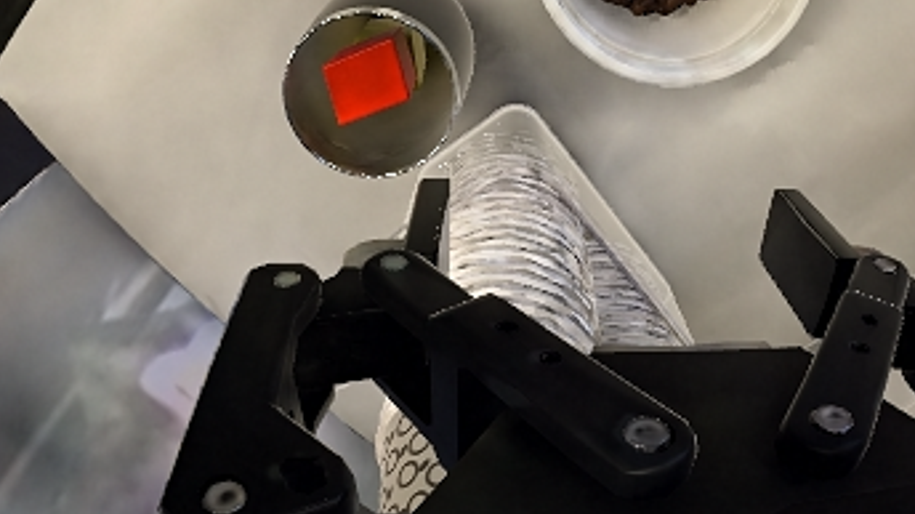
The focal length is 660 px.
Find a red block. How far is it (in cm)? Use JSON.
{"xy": [368, 65], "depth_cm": 28.1}
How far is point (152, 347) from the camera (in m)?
0.41
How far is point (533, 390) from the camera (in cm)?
8.1
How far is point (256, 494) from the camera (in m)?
0.07
